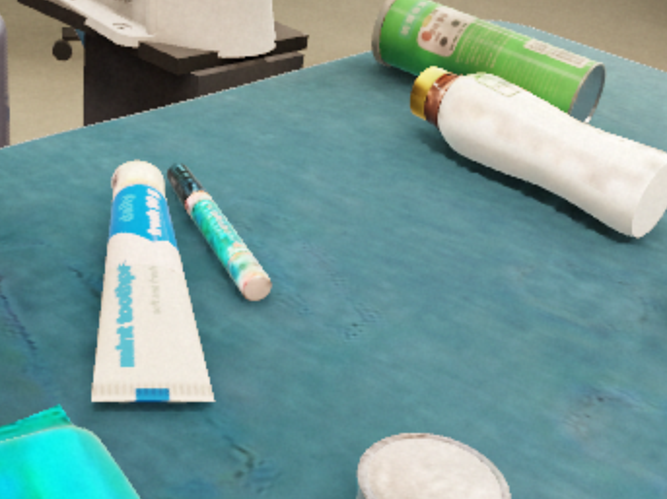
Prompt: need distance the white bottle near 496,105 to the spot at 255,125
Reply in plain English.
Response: About 182 mm.

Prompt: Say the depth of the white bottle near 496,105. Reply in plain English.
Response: Its depth is about 717 mm.

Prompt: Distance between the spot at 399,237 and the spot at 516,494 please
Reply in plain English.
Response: Close to 240 mm.

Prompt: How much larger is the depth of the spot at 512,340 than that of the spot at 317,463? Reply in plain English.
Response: Roughly 118 mm.

